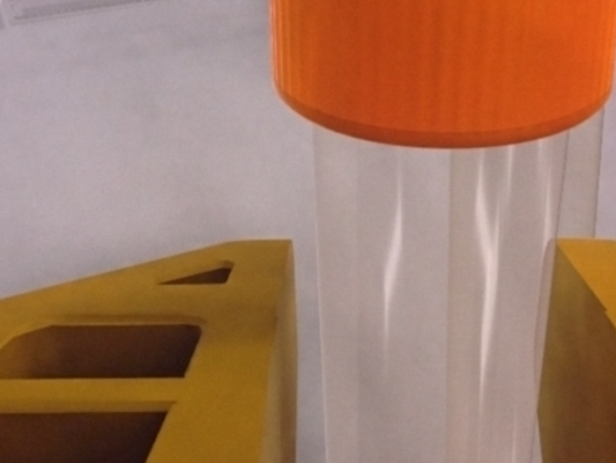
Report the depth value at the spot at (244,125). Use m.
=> 0.127 m
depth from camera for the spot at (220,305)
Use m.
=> 0.063 m
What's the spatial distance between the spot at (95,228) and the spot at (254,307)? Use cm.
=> 5.8 cm
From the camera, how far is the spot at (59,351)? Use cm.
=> 6.2 cm
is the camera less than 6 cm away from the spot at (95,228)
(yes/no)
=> no
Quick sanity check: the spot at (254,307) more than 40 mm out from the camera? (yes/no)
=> yes
